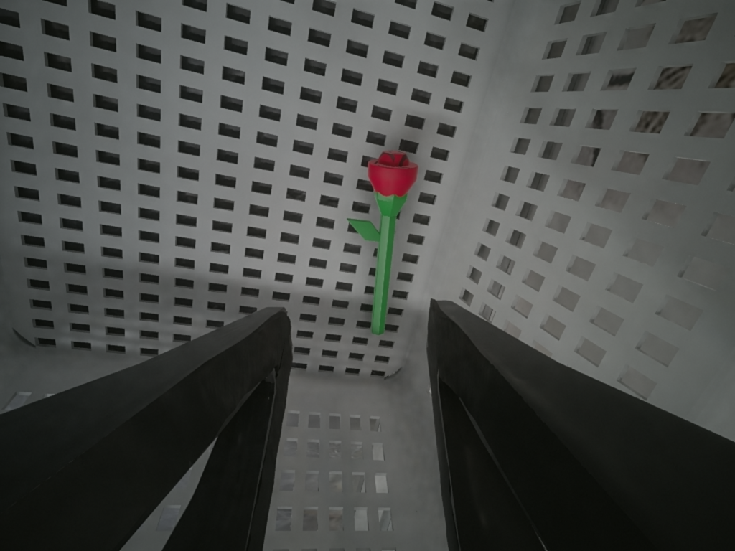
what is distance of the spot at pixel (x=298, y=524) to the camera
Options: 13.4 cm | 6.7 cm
13.4 cm

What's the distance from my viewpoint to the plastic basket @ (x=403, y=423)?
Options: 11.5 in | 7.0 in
7.0 in

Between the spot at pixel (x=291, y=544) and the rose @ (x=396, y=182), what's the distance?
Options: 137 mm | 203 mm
137 mm

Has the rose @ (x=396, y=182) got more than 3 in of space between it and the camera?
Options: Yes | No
Yes

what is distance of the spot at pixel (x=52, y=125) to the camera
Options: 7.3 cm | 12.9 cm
12.9 cm

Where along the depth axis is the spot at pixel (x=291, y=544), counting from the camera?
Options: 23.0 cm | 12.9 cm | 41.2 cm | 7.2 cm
12.9 cm

